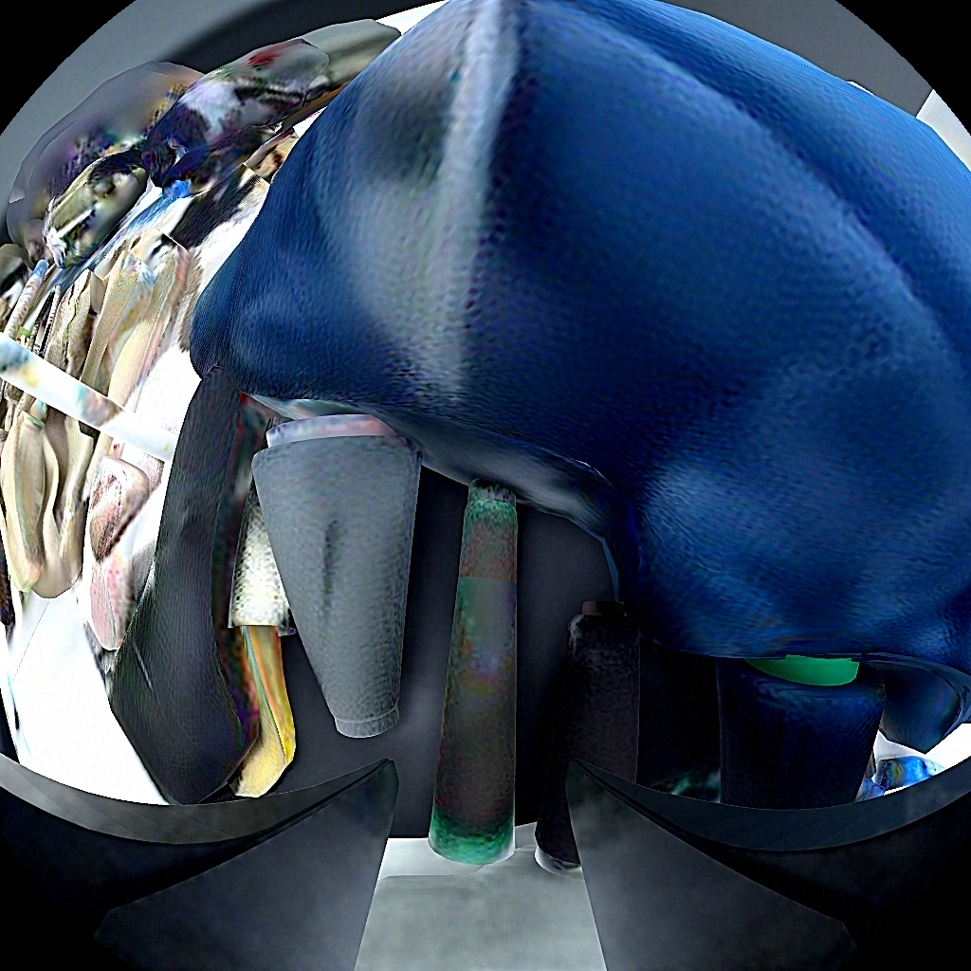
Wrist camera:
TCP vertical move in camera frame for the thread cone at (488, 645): up
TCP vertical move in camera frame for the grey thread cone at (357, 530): up
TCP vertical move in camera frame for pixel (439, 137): up
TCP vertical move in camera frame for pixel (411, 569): up
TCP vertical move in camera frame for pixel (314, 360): up
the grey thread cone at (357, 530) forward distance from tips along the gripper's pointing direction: 0.047 m
